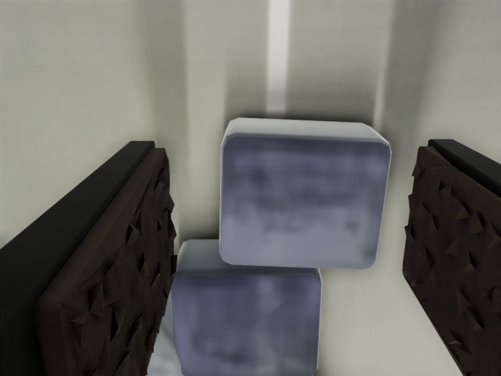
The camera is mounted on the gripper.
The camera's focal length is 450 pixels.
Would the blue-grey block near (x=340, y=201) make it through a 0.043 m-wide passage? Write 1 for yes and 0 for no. 1
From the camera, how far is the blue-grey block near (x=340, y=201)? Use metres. Roughly 0.086 m from the viewpoint.
